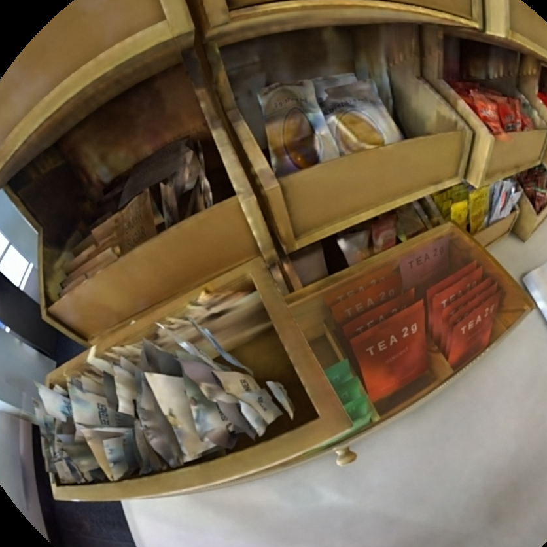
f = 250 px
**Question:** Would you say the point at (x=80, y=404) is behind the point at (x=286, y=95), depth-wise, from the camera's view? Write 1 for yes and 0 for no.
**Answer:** 0

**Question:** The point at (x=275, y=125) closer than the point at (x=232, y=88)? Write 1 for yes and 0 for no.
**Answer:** 1

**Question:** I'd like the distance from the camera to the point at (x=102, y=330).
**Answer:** 5.9 inches

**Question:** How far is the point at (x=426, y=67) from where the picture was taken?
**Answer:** 5.0 inches

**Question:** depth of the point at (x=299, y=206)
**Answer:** 5.4 inches

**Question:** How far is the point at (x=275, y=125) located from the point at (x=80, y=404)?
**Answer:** 7.2 inches

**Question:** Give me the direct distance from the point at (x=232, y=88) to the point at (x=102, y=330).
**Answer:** 9.2 inches

